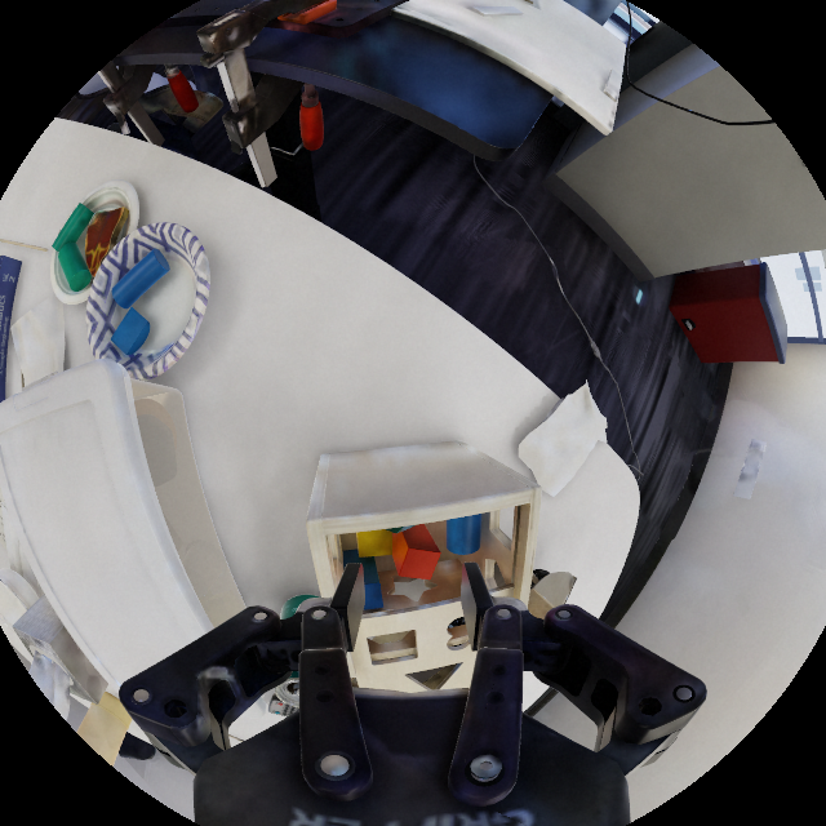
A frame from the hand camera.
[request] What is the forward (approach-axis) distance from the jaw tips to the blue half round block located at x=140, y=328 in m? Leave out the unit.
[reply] 0.089
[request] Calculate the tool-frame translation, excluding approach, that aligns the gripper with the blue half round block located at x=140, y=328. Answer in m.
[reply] left 0.257 and up 0.152
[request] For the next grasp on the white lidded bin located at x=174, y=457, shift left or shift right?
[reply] left
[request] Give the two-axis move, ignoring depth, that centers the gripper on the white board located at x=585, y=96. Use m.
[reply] right 0.139 and up 0.329
